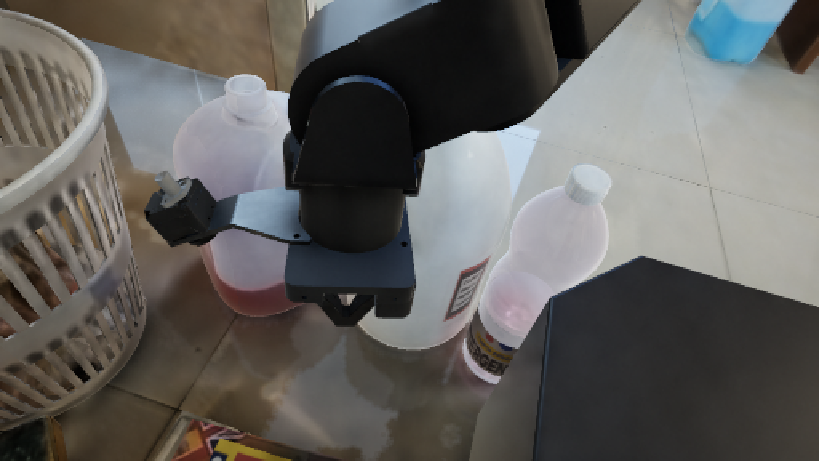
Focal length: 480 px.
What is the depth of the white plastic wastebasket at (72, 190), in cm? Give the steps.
True size ~ 32.5 cm
Endpoints: (72, 35), (72, 406)
Size in the image = 406 - 35 = 371 px
Distance = focal length * true size / size in the image = 480 * 32.5 / 371 = 42.0 cm
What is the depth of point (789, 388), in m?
0.283
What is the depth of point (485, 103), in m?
0.195
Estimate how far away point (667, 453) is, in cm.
24.8
